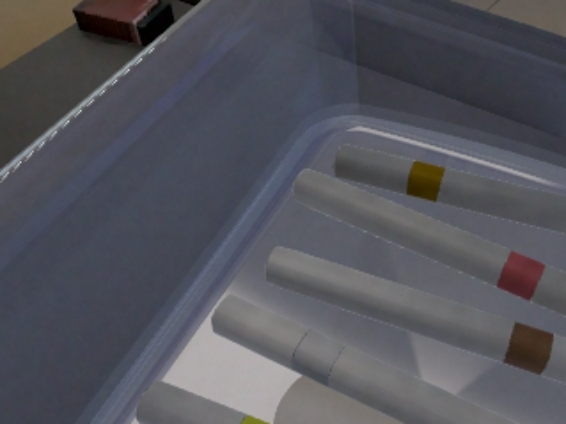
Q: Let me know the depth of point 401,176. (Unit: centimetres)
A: 23.2 cm.
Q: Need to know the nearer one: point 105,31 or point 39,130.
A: Point 39,130.
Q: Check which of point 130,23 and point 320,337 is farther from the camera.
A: Point 130,23.
